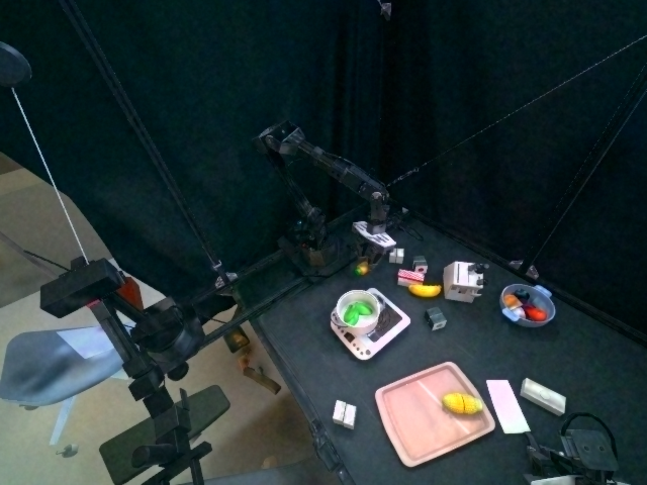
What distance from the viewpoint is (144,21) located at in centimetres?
48.9

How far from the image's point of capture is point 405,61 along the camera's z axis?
0.812 meters

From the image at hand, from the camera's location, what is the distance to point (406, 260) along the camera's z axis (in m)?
0.917

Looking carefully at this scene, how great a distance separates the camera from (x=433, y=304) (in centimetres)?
78.2

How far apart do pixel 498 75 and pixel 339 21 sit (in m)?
0.425

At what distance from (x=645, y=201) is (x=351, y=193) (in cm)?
77.1

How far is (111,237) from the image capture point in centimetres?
73.5

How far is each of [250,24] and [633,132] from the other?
0.826 metres

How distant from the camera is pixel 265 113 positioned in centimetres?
74.9

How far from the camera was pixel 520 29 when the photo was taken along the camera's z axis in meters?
0.570

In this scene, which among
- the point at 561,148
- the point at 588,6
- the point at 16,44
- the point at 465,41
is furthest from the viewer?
the point at 465,41

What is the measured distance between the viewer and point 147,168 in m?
0.625

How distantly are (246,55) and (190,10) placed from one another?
0.130m

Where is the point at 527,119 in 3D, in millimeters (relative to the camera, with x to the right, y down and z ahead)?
(491, -296, 635)

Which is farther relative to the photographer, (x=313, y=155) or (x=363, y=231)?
(x=363, y=231)

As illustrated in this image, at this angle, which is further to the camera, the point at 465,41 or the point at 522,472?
the point at 465,41

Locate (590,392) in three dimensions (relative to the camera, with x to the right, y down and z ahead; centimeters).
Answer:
(59.3, 33.3, 58.5)
